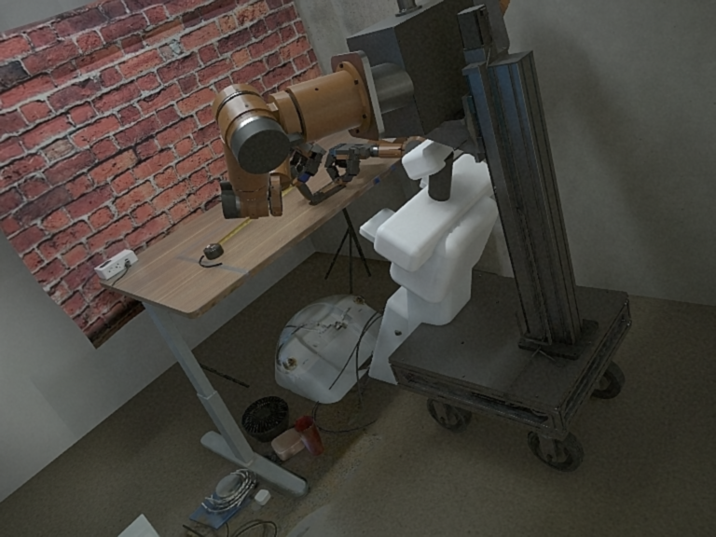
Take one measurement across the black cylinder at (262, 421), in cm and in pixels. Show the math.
Actual size: about 20.2 cm
Edge pixels: (246, 433), (286, 404)
Size in pixels = sqrt((286 - 246)^2 + (433 - 404)^2) = 49 px
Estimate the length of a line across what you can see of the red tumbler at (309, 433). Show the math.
Actual size: about 16.2 cm
Edge pixels: (299, 417), (322, 452)
Size in pixels = sqrt((322 - 299)^2 + (452 - 417)^2) = 42 px
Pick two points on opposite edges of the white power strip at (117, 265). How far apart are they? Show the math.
Actual size: about 14.6 cm
Edge pixels: (102, 278), (134, 253)
Size in pixels = sqrt((134 - 102)^2 + (278 - 253)^2) = 41 px
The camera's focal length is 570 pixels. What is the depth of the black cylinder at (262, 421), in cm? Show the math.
Depth = focal length * actual size / size in pixels = 570 * 20.2 / 49 = 235.0 cm
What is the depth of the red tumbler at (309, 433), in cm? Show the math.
Depth = focal length * actual size / size in pixels = 570 * 16.2 / 42 = 219.9 cm
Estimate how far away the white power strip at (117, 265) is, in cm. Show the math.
Depth = focal length * actual size / size in pixels = 570 * 14.6 / 41 = 203.0 cm
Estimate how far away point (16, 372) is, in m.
2.65
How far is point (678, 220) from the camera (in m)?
2.11
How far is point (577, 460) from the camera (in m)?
1.71
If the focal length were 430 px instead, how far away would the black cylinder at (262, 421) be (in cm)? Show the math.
Depth = focal length * actual size / size in pixels = 430 * 20.2 / 49 = 177.3 cm
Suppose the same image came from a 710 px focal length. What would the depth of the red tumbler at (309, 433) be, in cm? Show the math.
Depth = focal length * actual size / size in pixels = 710 * 16.2 / 42 = 273.9 cm
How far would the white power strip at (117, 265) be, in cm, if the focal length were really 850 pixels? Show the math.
Depth = focal length * actual size / size in pixels = 850 * 14.6 / 41 = 302.7 cm
